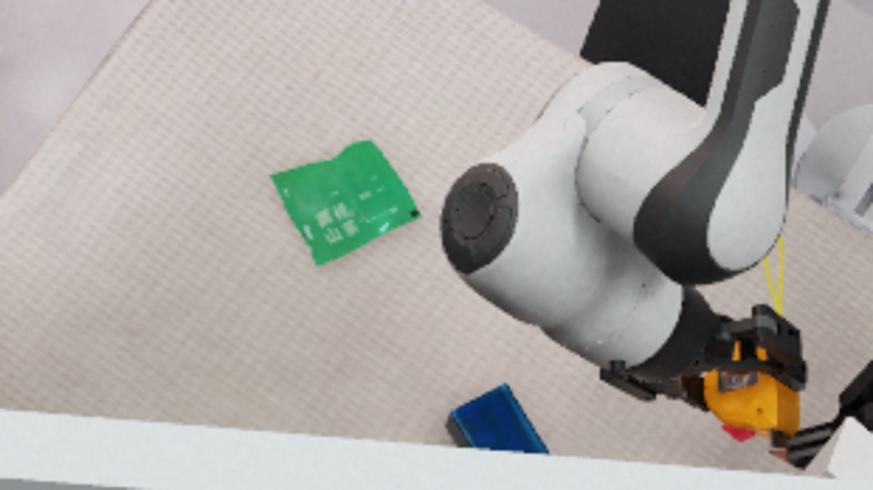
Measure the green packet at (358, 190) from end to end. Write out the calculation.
Actual size ≈ 9.7 cm
Opposite edges: (293, 223), (395, 172)
Apparent size = √((395 - 293)² + (223 - 172)²) = 114 px
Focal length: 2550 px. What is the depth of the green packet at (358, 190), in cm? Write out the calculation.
Distance = focal length × actual size / apparent size = 2550 × 9.7 / 114 = 217.0 cm
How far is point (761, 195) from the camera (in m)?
1.55
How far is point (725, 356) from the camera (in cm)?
176.5
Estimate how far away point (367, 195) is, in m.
2.07
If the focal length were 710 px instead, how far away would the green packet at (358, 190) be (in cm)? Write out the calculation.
Distance = focal length × actual size / apparent size = 710 × 9.7 / 114 = 60.4 cm
